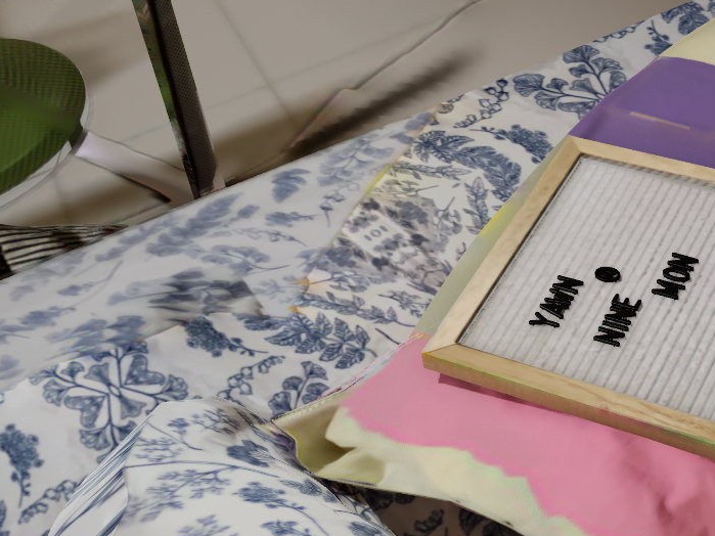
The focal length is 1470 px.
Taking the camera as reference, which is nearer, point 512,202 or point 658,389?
point 658,389

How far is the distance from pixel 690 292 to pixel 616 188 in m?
0.11

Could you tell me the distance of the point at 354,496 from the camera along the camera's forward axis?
960mm

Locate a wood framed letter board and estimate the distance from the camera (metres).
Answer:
(689, 340), 0.914 metres

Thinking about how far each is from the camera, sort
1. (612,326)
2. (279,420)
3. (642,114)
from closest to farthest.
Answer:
(612,326) < (279,420) < (642,114)

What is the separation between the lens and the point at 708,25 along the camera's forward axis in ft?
3.76

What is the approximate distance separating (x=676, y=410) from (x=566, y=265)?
0.15 metres

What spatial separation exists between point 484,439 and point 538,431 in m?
0.04

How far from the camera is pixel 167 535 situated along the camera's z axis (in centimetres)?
84.0

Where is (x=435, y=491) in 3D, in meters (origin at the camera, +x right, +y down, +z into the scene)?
(0.048, 0.139, 0.918)

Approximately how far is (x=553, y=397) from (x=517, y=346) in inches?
1.94

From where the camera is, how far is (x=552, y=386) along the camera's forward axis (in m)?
0.90

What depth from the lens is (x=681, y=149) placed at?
106.0 cm

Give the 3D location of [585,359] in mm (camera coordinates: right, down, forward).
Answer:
(142, 57, 915)

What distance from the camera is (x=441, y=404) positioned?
941 millimetres

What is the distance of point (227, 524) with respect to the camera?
83.6 centimetres

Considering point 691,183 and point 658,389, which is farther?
point 691,183

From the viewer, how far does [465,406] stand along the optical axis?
933 mm
